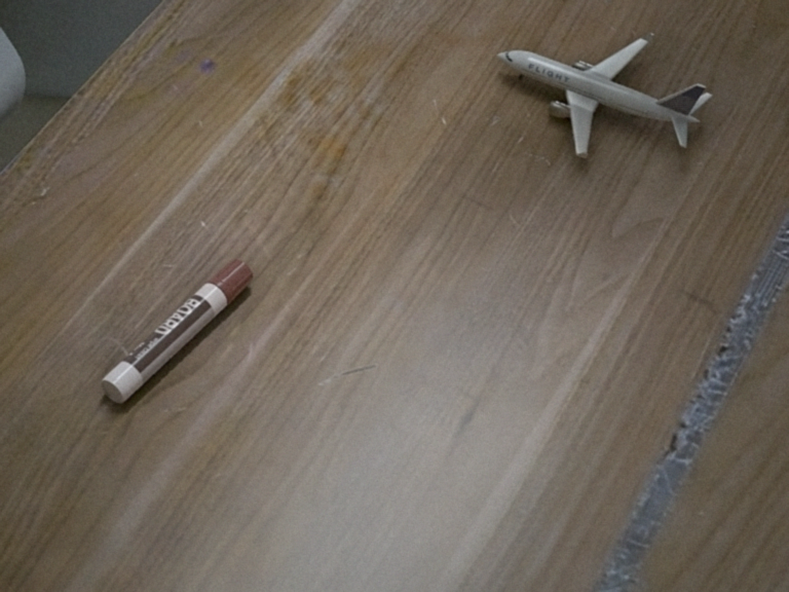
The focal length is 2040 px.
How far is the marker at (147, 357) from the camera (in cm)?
127.7
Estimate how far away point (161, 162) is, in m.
1.339
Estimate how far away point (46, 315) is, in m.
1.254
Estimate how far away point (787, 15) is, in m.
1.470
